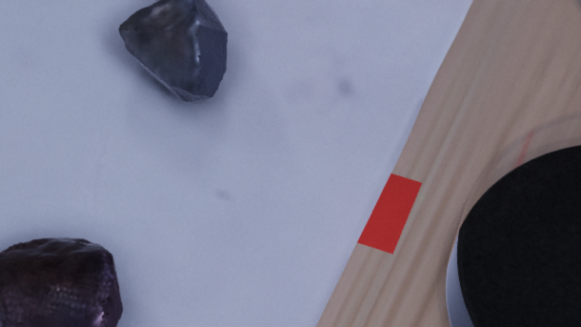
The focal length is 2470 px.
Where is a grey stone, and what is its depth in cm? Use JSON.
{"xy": [176, 43], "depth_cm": 54.1}
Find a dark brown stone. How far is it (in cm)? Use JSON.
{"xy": [83, 297], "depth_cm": 50.6}
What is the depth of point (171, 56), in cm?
54.3
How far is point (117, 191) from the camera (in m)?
0.541
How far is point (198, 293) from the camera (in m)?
0.530
